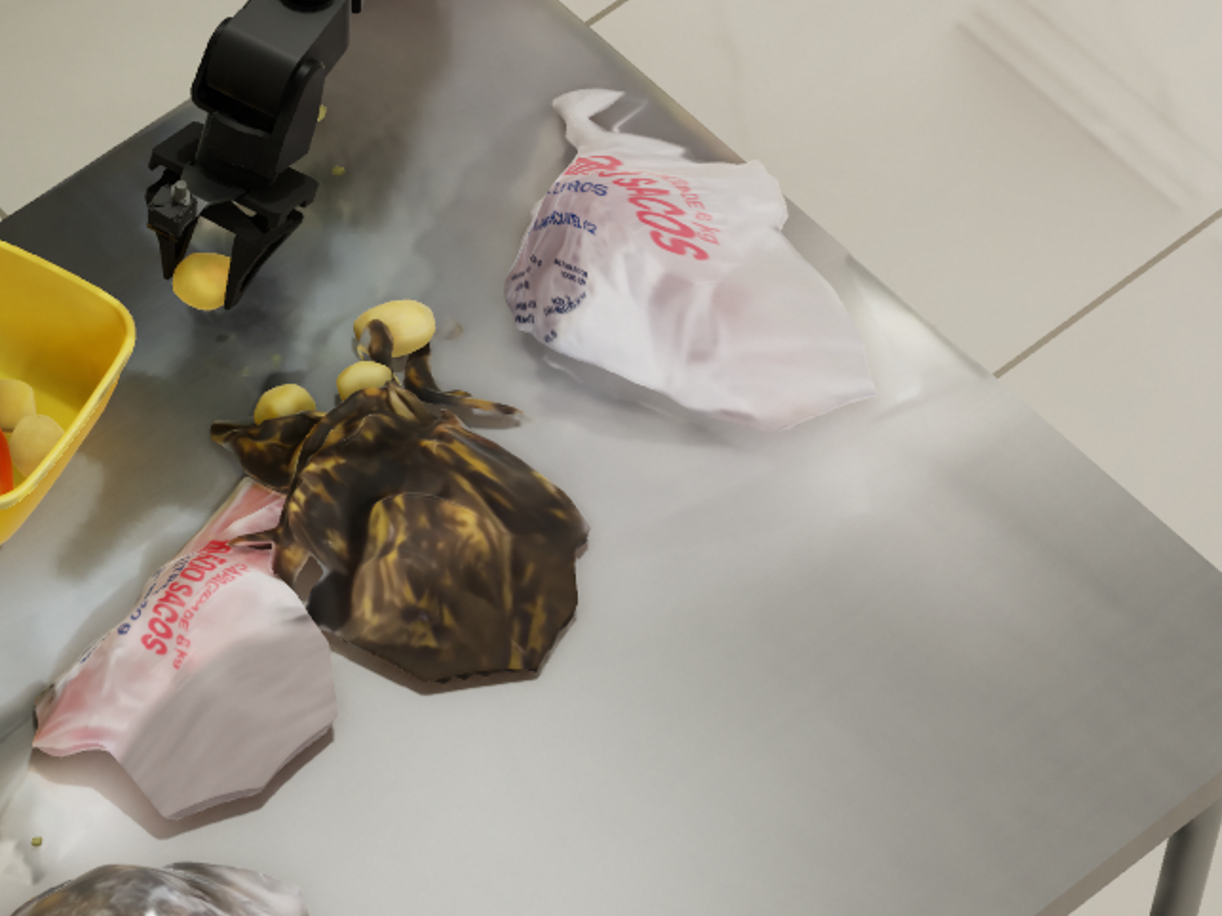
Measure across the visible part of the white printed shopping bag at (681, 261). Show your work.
Actual size ≈ 24.8 cm
Opposite edges: (541, 199), (862, 343)
Apparent size = sqrt((862 - 541)^2 + (343 - 199)^2) = 352 px
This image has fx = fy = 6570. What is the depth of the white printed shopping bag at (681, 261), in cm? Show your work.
Depth = focal length * actual size / apparent size = 6570 * 24.8 / 352 = 462.9 cm
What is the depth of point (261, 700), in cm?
442.2
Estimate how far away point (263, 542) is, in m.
4.486
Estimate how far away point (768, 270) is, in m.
4.626
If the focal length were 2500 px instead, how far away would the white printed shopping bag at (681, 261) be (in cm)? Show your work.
Depth = focal length * actual size / apparent size = 2500 * 24.8 / 352 = 176.1 cm
